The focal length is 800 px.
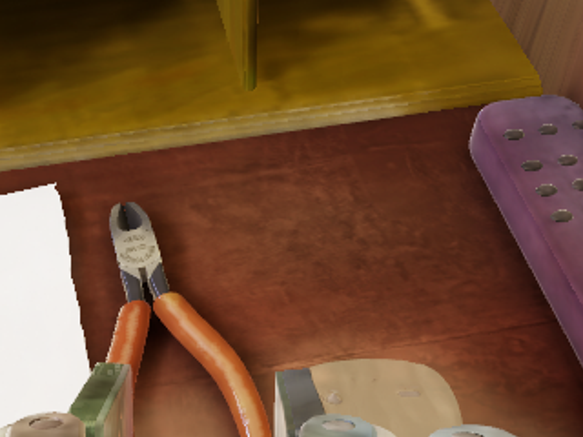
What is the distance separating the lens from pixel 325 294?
11.01 inches

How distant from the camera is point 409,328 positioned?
10.73 inches

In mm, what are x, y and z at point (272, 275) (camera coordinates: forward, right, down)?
(283, -7, 20)

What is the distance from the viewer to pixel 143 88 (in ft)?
1.10

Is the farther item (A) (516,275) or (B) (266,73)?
(B) (266,73)

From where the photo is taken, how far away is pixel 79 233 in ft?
0.95

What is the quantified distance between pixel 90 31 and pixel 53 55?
0.02m

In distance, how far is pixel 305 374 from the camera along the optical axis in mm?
163

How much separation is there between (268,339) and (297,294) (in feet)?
0.07

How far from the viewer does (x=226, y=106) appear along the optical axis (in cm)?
32.9

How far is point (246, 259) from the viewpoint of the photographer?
0.29m

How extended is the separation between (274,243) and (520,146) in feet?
0.32

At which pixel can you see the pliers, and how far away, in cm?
(128,224), 29.0 cm

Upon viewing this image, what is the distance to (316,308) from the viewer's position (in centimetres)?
27.6

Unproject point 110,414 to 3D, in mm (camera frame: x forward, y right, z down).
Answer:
(137, -31, 34)

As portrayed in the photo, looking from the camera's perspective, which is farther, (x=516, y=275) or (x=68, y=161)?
(x=68, y=161)

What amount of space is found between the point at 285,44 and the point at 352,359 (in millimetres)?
156
